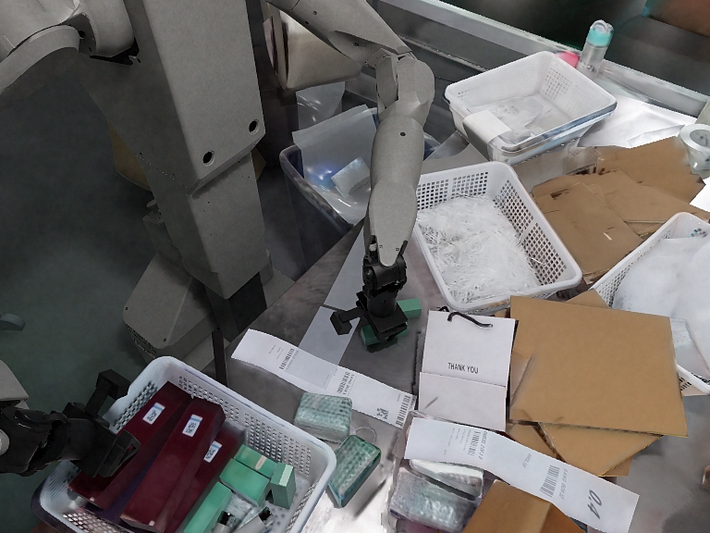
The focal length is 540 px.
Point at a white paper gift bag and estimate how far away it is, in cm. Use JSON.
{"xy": [474, 345], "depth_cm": 99.2}
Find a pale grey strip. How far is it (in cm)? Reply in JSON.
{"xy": [323, 336], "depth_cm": 116.2}
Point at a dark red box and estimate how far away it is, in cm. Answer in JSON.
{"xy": [168, 464], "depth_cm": 88.1}
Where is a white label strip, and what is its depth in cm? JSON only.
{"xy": [489, 454], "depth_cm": 86.7}
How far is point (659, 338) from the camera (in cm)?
100.8
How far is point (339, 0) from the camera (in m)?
1.02
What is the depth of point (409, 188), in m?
1.00
